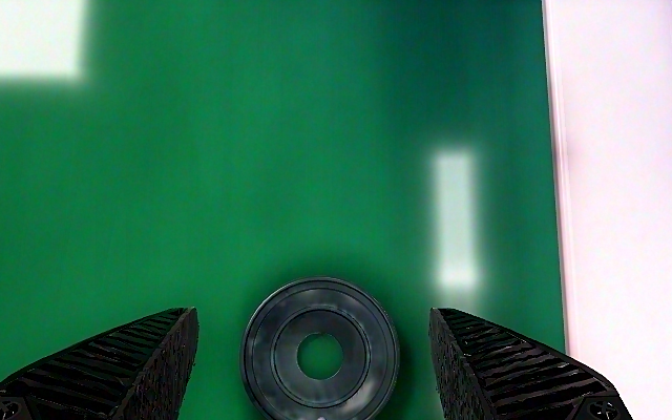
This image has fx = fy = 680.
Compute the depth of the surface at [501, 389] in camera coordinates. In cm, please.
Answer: 12.8 cm
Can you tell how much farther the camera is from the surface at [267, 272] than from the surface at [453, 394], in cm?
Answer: 5.7 cm
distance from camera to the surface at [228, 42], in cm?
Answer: 22.2 cm
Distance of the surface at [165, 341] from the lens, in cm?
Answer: 14.7 cm
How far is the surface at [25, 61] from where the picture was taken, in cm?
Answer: 22.1 cm
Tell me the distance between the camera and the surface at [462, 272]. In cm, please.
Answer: 20.4 cm
